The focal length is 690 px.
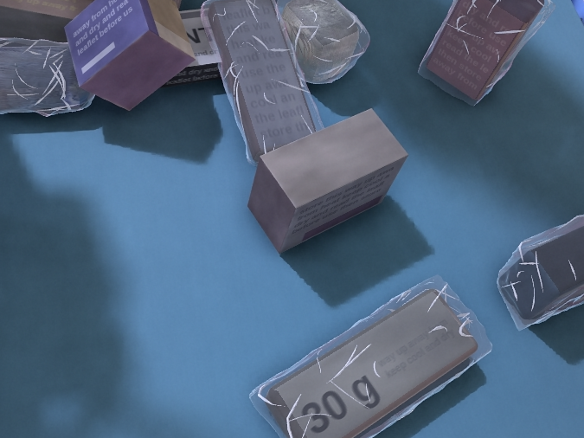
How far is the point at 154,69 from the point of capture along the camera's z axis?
11.83 inches

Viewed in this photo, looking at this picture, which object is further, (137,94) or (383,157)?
(137,94)

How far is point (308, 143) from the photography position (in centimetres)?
27.9

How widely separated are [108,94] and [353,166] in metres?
0.12

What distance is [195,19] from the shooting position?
13.32 inches

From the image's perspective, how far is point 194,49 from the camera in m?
0.33

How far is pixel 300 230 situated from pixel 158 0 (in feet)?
0.39

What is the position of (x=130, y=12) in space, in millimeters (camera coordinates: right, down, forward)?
(-68, -87, 287)

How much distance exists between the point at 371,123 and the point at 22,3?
16.7 centimetres

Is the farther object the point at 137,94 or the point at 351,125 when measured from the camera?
the point at 137,94

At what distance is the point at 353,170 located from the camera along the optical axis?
27.7 centimetres

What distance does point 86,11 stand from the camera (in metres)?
0.30

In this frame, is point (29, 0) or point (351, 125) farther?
point (29, 0)

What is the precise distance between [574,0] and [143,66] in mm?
558

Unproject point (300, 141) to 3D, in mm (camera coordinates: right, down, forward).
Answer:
(4, -31, 279)

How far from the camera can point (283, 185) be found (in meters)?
0.27

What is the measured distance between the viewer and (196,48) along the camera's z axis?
330 mm
